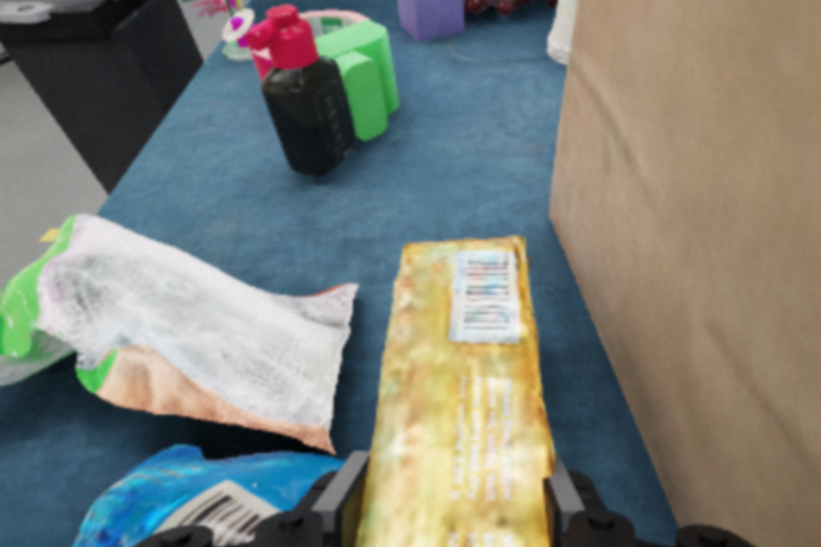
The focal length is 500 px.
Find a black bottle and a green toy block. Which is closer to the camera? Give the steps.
Black bottle: pixel (308, 97), depth ≈ 30.5 cm
Green toy block: pixel (377, 88), depth ≈ 35.9 cm
Depths: 30.5 < 35.9
Closer: black bottle
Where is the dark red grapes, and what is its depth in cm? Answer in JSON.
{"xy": [503, 5], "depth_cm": 51.6}
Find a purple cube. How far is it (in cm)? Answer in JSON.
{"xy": [443, 16], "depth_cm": 49.7}
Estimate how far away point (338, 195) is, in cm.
33.2
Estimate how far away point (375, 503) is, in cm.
11.6
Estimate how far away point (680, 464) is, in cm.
17.6
